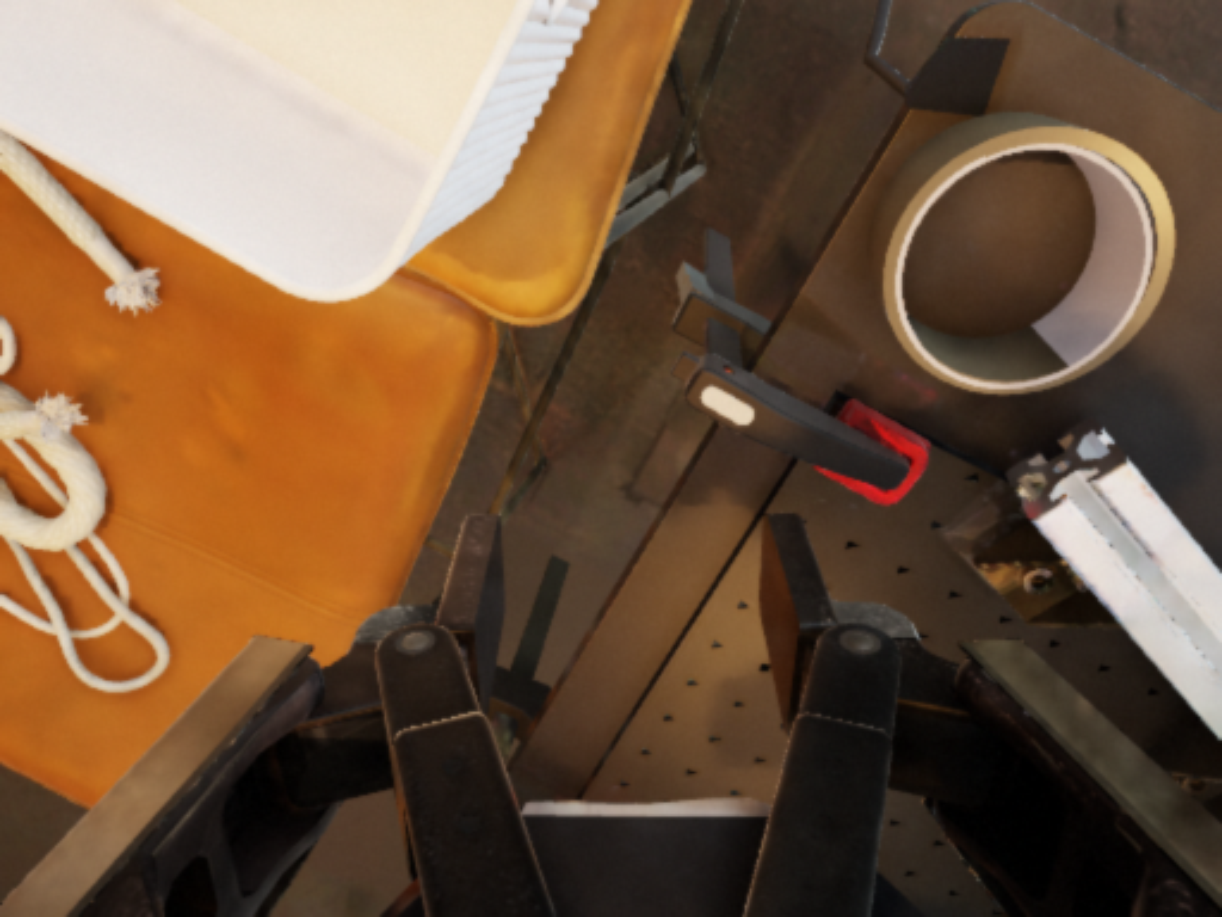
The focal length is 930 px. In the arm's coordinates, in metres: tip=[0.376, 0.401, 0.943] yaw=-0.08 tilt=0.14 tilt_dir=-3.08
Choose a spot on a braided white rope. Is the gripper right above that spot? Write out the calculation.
Braided white rope: pixel (29, 170)
Going straight down, the gripper lands at: (730, 96)
Gap right in the picture: about -0.301 m
Gap up in the picture: about 0.030 m, after correcting for the viewing angle (in raw pixels, the point is below the landing spot)
Picture right, in the arm's axes = (cos(yaw), sin(yaw)) = (cos(-0.08), sin(-0.08)) = (0.997, -0.080)
Picture up, in the arm's axes = (-sin(yaw), cos(yaw)) = (0.080, 0.997)
Move = gap right * picture right + gap up * picture up = -0.301 * (0.997, -0.080) + 0.030 * (0.080, 0.997) = (-0.298, 0.054) m
Goal = tip + move = (0.376, 0.401) + (-0.298, 0.054) = (0.078, 0.455) m
Length of the move = sqrt((-0.298)^2 + 0.054^2) = 0.303 m
Lined up (within 0.02 m)? 0.303 >= 0.02, so no
